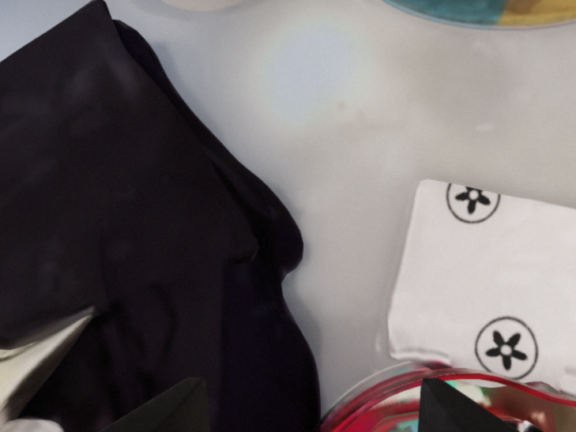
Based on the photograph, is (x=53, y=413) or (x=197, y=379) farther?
(x=53, y=413)

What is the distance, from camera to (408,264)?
0.274m

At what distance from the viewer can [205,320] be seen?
241 mm

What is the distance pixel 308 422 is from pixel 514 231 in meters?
0.137

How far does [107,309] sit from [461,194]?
6.81 inches

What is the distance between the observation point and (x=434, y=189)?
0.921 ft

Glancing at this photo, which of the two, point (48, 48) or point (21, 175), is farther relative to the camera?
point (48, 48)

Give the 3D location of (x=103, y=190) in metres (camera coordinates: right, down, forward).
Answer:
(-0.075, -0.010, 0.237)

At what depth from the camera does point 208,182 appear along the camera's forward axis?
0.826 feet

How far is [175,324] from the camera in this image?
0.235 m

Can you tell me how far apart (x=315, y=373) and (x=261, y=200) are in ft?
0.289

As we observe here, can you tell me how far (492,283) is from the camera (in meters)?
0.269

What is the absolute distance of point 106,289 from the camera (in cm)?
22.9

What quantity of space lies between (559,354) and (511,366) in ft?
0.078

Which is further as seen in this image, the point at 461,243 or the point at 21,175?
the point at 461,243

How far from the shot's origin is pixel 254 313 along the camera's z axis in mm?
262

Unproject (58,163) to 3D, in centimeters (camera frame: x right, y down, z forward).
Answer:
(-9.2, -2.1, 23.4)
